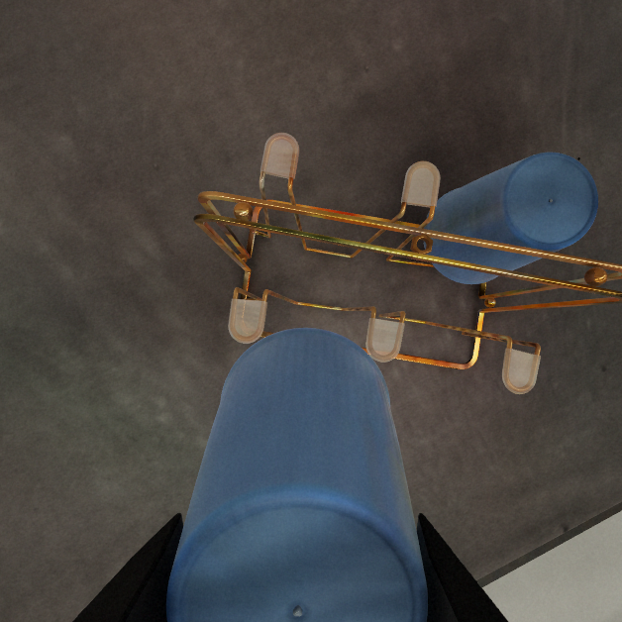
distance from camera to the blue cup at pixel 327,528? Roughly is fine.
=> The blue cup at pixel 327,528 sits about 8 cm away.
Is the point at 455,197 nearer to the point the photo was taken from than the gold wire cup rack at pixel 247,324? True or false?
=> false
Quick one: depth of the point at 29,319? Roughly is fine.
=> It's roughly 35 cm from the lens.
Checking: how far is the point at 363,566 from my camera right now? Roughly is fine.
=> Depth: 8 cm.
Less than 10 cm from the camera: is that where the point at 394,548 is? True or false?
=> true
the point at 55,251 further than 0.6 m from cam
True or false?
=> false
